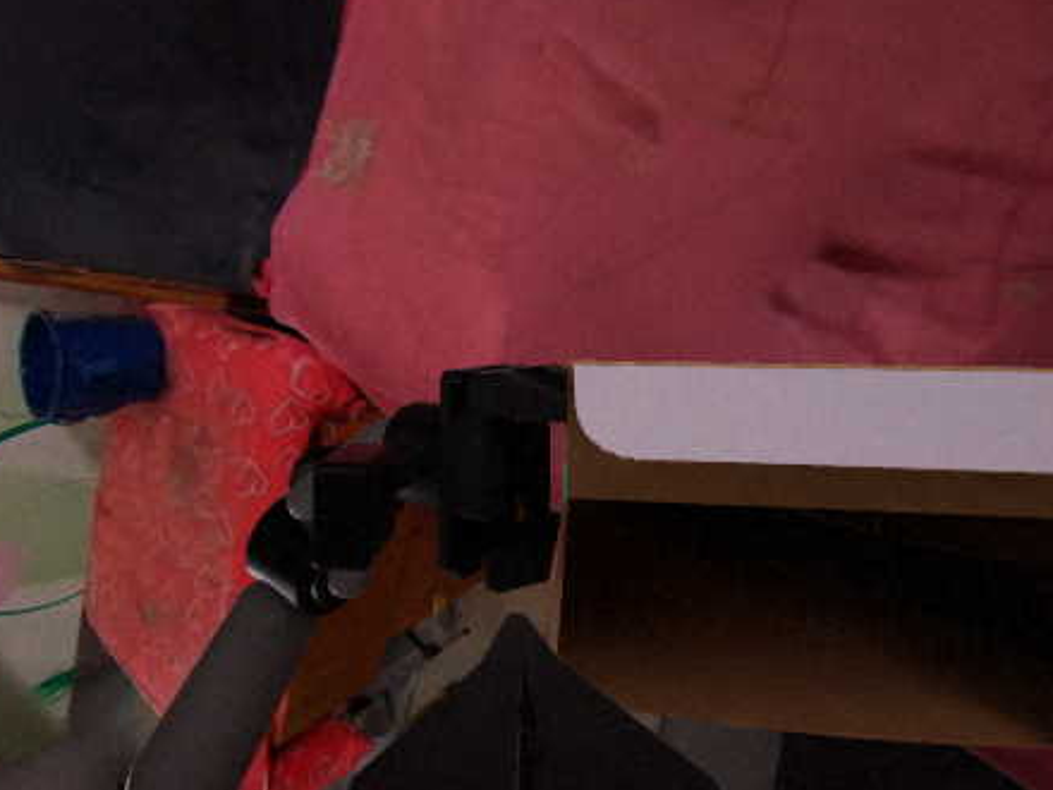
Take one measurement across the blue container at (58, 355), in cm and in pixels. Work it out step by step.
Actual size: about 9.3 cm
Edge pixels: (88, 421), (95, 314)
Size in the image = sqrt((95 - 88)^2 + (421 - 314)^2) = 107 px
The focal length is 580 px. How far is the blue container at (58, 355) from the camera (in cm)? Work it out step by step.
Depth = focal length * actual size / size in the image = 580 * 9.3 / 107 = 50.4 cm
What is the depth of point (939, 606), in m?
0.189
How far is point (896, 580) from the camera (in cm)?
20.1
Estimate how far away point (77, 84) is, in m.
0.473
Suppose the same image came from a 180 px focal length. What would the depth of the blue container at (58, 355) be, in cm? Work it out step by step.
Depth = focal length * actual size / size in the image = 180 * 9.3 / 107 = 15.6 cm
